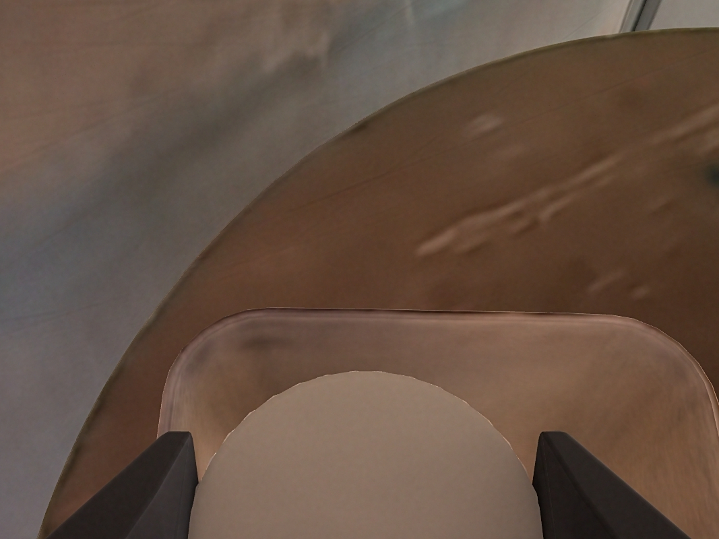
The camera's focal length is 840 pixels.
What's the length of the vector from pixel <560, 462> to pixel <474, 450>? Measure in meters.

0.015 meters

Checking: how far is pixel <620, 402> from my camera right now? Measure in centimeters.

20.1 centimeters

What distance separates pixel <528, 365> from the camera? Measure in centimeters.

19.5 centimeters

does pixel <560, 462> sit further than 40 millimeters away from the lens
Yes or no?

Yes

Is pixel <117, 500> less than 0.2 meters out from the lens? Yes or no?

Yes

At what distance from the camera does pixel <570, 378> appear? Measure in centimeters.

20.0 centimeters

